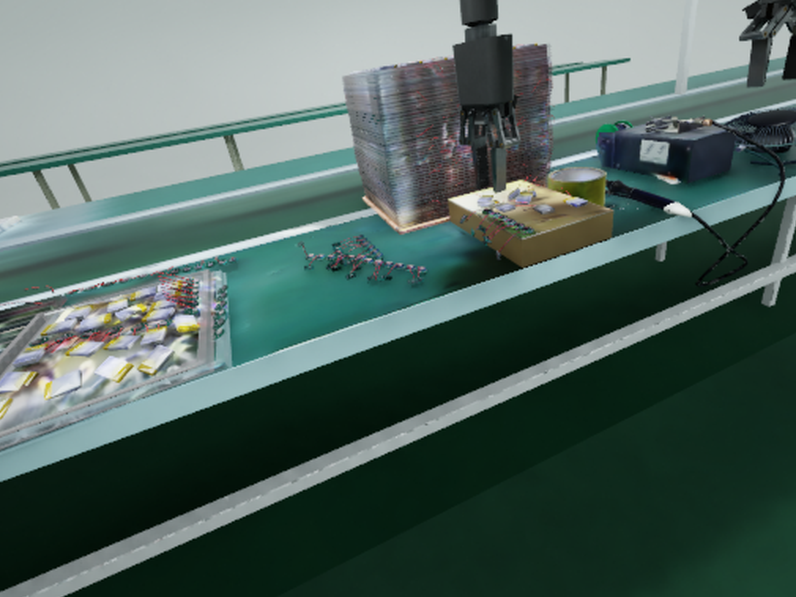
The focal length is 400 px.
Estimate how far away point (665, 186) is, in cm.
69.3
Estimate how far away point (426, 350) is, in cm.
153.2
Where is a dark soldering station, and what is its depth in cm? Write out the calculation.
Pixel: (705, 153)
Edge pixels: (687, 183), (689, 119)
Span in pixels = √((689 - 687)² + (183 - 119)²) = 64 px
Real span ≈ 11.6 cm
Depth = focal length × real span / span in pixels = 400 × 11.6 / 64 = 72.5 cm
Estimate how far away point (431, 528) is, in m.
0.944
